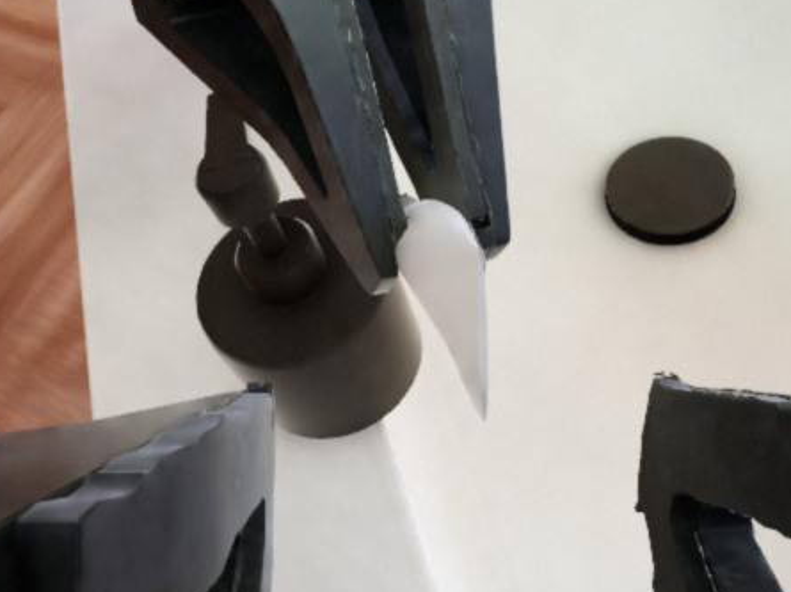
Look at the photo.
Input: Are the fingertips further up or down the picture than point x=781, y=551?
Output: up
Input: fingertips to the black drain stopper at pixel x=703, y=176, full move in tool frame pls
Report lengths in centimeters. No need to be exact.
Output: 18 right, then 7 down, then 40 forward
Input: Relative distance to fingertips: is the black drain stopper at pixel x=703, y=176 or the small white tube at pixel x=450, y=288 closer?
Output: small white tube
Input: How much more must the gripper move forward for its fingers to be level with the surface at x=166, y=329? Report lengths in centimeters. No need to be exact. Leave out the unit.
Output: 27
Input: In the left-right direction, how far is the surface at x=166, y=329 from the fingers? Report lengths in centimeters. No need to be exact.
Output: 9 left
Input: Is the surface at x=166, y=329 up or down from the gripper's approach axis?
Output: down
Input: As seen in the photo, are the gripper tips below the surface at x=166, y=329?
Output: yes
